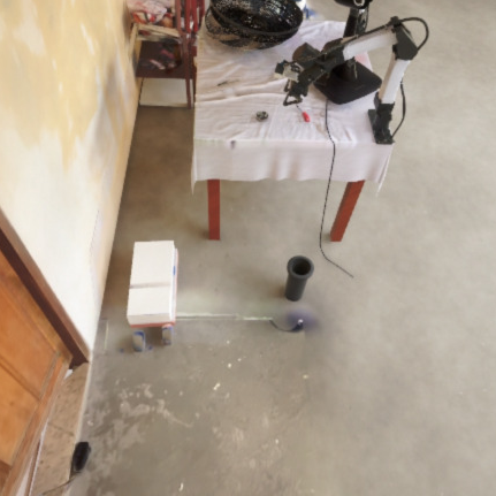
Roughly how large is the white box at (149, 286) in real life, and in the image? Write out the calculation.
Physical size ~ 38.6 cm
Edges: (148, 322), (152, 241)
Size in the image = sqrt((152 - 148)**2 + (322 - 241)**2) = 81 px
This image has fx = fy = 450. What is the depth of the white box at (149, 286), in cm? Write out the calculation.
Depth = focal length * physical size / size in the image = 450 * 38.6 / 81 = 214.4 cm
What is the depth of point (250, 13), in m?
2.142
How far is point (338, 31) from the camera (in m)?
2.270
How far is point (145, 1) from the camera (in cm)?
255.2
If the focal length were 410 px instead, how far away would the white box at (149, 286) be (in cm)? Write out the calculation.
Depth = focal length * physical size / size in the image = 410 * 38.6 / 81 = 195.4 cm
